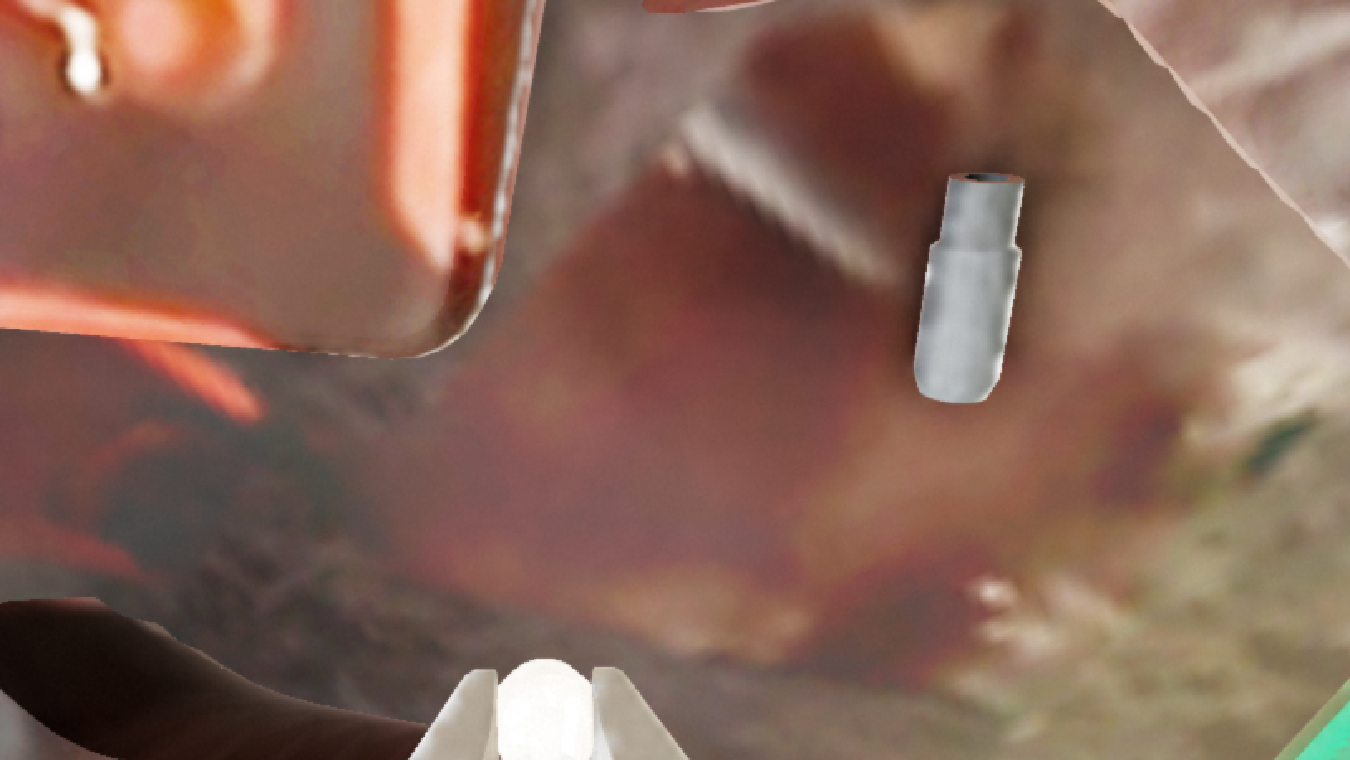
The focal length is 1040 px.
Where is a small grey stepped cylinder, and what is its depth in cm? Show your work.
Location: (984, 224)
Opposite edges: (950, 403), (988, 172)
Apparent size = sqrt((988 - 950)^2 + (403 - 172)^2) = 234 px
True size: about 3.3 cm
Distance = focal length * true size / apparent size = 1040 * 3.3 / 234 = 14.7 cm
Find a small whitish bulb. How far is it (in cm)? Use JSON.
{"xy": [549, 732], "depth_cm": 11.0}
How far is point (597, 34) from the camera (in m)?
0.150
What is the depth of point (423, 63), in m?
0.108
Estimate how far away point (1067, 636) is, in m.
0.184
